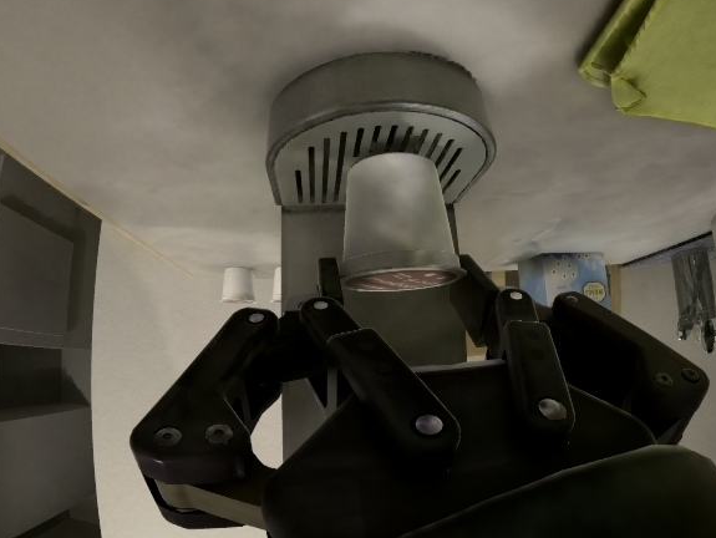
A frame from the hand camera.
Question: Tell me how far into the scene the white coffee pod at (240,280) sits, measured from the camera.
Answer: 514 mm.

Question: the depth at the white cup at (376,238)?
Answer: 140 mm.

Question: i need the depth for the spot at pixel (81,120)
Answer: 165 mm.

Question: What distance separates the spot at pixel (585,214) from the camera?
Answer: 370 mm.

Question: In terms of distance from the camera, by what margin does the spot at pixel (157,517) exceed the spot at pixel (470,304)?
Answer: 474 mm.

